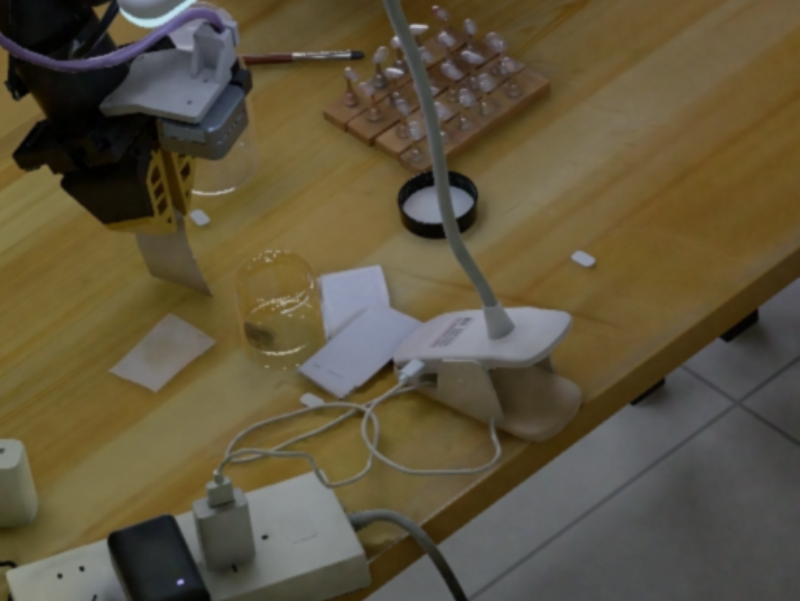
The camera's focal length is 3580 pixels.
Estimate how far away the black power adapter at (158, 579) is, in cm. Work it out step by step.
Real span ≈ 4.3 cm
Endpoints: (124, 594), (195, 564)
Apparent span = sqrt((195 - 124)^2 + (594 - 564)^2) = 77 px
Depth = focal length * real span / apparent span = 3580 * 4.3 / 77 = 199.9 cm
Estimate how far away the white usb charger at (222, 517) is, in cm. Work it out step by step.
Real span ≈ 3.0 cm
Endpoints: (194, 523), (249, 513)
Apparent span = sqrt((249 - 194)^2 + (523 - 513)^2) = 56 px
Depth = focal length * real span / apparent span = 3580 * 3.0 / 56 = 191.8 cm
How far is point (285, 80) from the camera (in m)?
2.304
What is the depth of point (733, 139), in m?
2.204
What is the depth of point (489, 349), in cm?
201.8
